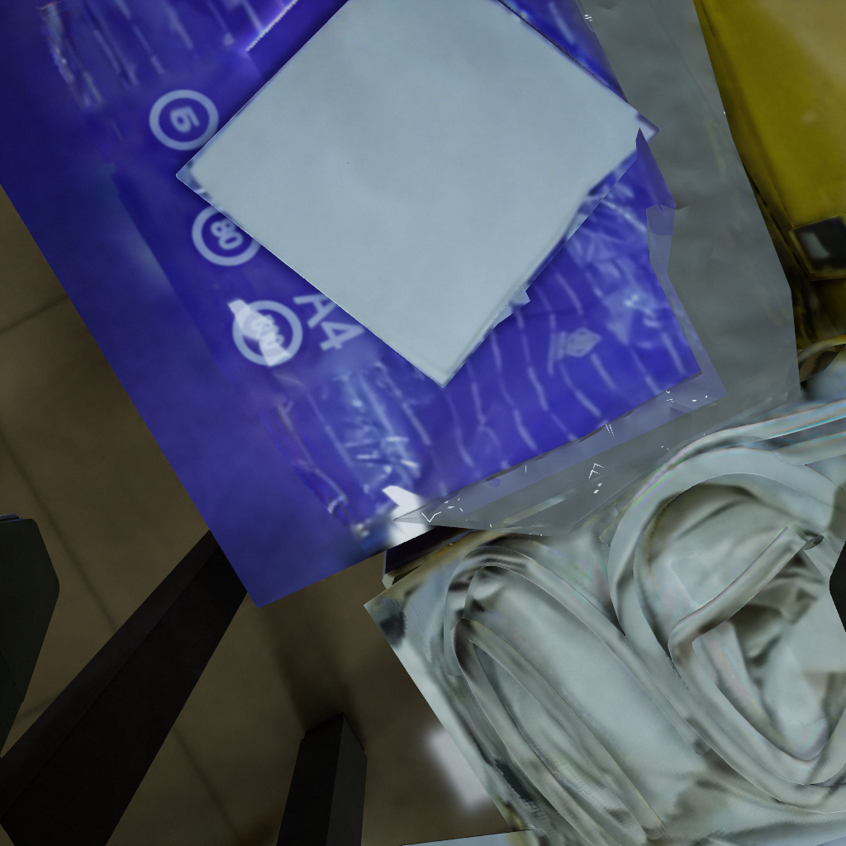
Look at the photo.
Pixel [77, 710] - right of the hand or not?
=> No.
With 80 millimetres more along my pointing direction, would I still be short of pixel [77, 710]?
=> Yes.
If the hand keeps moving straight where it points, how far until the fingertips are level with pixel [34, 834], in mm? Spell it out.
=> Eighty-eight millimetres.
